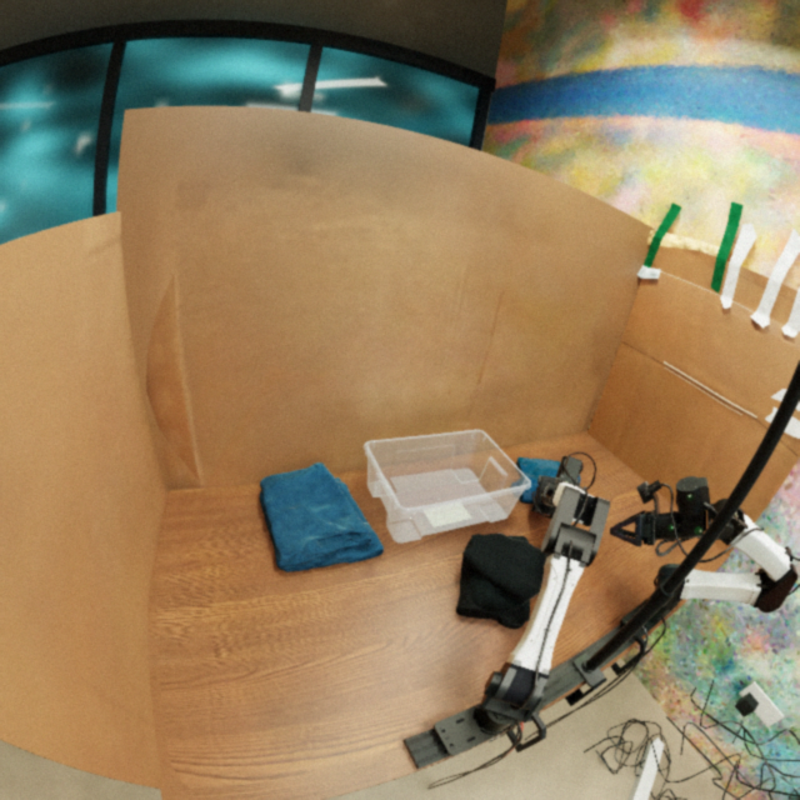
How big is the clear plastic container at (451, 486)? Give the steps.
Actual size ≈ 42.2 cm
Edge pixels: (371, 493), (527, 476)
Size in the image = √((527 − 371)² + (493 − 476)²) = 157 px
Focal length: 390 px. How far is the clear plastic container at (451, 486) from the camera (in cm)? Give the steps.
Distance from the camera = focal length × actual size / size in the image = 390 × 42.2 / 157 = 104.8 cm
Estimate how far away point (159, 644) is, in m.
0.54
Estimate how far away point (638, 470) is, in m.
1.32
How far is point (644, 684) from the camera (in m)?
1.17
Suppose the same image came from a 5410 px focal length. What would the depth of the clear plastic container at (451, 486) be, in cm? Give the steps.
Distance from the camera = focal length × actual size / size in the image = 5410 × 42.2 / 157 = 1454.2 cm
